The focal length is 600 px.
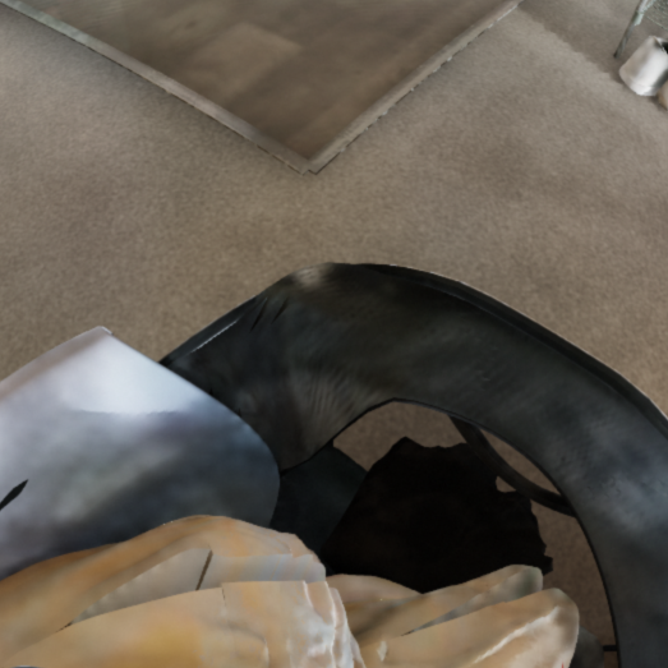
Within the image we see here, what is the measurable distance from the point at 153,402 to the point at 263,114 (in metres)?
0.930

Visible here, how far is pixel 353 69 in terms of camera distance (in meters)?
1.108

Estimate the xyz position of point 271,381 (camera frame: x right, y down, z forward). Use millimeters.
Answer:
(-31, 23, 293)

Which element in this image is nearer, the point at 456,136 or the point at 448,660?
the point at 448,660

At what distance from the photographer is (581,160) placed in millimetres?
1032

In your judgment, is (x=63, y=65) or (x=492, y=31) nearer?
(x=63, y=65)

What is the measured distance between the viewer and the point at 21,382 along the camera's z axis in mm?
199

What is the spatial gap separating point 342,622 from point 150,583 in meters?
0.066

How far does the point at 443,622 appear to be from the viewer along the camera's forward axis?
22.8 cm

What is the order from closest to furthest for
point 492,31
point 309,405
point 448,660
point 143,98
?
point 448,660 < point 309,405 < point 143,98 < point 492,31

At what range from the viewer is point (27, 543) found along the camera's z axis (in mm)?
217

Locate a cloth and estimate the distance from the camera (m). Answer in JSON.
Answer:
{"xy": [111, 408], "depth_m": 0.212}

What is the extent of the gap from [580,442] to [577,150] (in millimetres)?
996

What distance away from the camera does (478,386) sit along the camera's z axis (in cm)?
22.7

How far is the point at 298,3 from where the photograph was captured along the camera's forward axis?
1.214 m

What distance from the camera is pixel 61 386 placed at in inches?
7.90

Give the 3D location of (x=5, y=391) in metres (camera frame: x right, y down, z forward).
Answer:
(-0.121, 0.019, 0.197)

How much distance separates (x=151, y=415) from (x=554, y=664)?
0.639 ft
